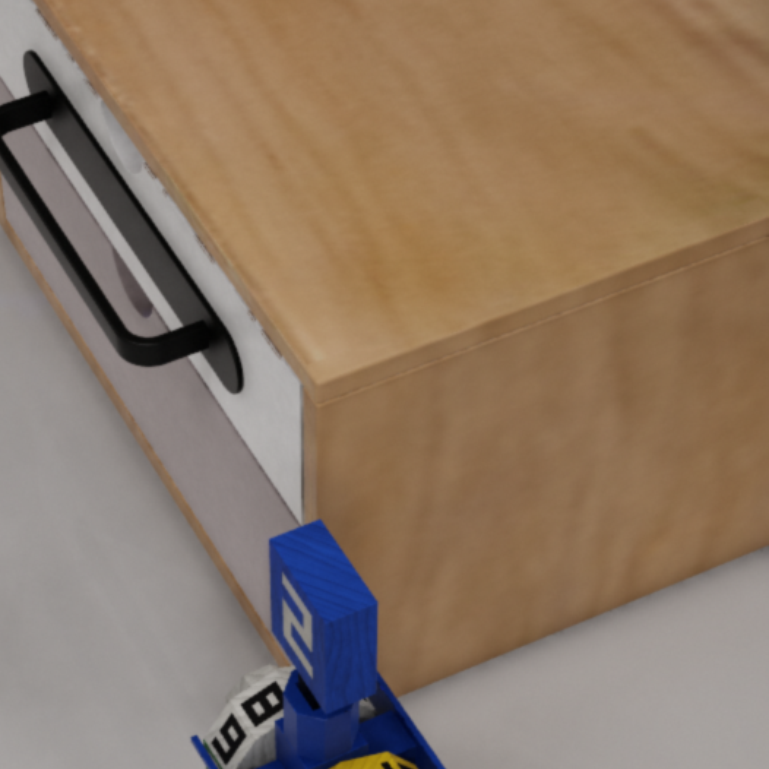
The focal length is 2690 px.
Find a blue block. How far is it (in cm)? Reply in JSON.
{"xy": [313, 595], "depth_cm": 85.8}
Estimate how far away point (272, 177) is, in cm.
102.3
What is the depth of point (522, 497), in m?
1.054
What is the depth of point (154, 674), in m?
1.128
